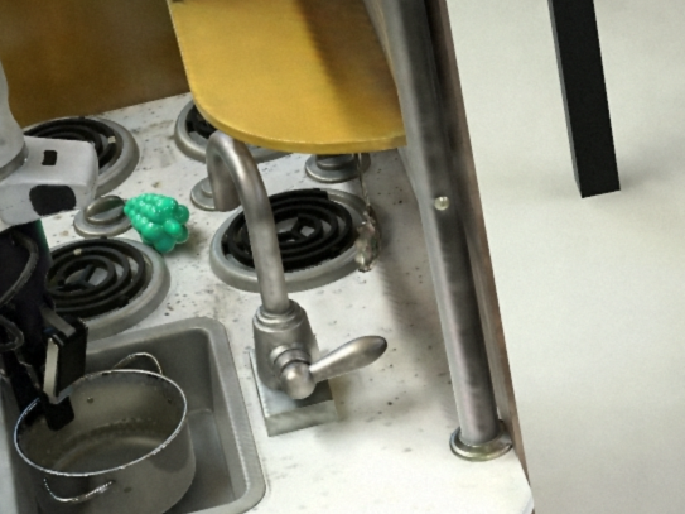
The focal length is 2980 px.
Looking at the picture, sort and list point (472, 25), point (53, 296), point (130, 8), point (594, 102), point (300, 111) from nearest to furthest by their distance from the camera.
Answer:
point (300, 111) < point (53, 296) < point (130, 8) < point (594, 102) < point (472, 25)

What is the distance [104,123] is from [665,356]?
2.687ft

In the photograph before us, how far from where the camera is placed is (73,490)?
6.958 feet

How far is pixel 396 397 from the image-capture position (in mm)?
2116

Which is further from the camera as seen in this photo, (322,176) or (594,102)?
(594,102)

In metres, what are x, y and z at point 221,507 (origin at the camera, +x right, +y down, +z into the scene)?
(-0.083, 0.171, 2.039)

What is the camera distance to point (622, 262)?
324.5 centimetres

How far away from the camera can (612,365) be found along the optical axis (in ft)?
10.123

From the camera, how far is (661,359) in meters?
3.080

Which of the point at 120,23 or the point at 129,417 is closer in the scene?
the point at 129,417

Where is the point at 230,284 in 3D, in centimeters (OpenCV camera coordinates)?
(-8.6, 2.1, 227.6)

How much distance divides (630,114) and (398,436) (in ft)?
4.884

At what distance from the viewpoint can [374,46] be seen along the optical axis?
2.042 meters

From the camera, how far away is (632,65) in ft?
11.813

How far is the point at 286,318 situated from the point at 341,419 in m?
0.082

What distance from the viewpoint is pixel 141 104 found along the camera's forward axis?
254.2 centimetres
